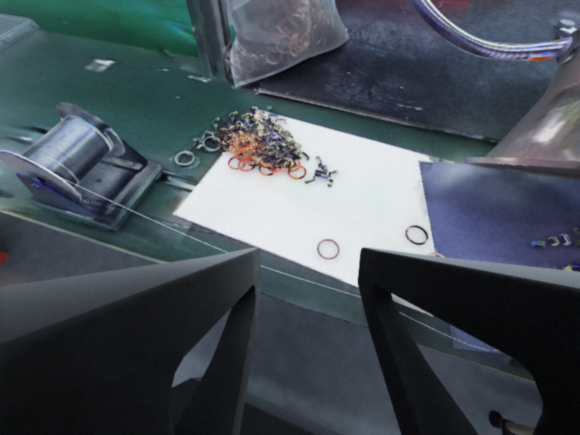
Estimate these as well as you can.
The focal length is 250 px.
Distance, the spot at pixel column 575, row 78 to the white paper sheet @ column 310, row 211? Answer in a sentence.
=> distance from the spot at pixel column 575, row 78 to the white paper sheet @ column 310, row 211 is roughly 9.8 inches
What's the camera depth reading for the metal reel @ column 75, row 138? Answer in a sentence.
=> The metal reel @ column 75, row 138 lies at roughly 9.9 inches from the camera.
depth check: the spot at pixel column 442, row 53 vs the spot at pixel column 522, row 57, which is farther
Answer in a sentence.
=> Checking the spot at pixel column 442, row 53 against the spot at pixel column 522, row 57, the farther from the camera turns out to be the spot at pixel column 442, row 53.
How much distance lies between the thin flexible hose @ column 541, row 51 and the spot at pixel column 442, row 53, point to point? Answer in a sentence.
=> The segment joining the thin flexible hose @ column 541, row 51 and the spot at pixel column 442, row 53 has a length of 11.6 inches.
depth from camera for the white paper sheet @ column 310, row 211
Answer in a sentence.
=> The distance between the lens and the white paper sheet @ column 310, row 211 is 11.7 inches.
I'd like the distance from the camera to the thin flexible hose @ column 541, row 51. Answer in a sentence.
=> In camera coordinates, the thin flexible hose @ column 541, row 51 has a depth of 8.6 inches.
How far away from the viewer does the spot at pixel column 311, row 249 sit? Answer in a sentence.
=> The spot at pixel column 311, row 249 has a depth from the camera of 10.7 inches.
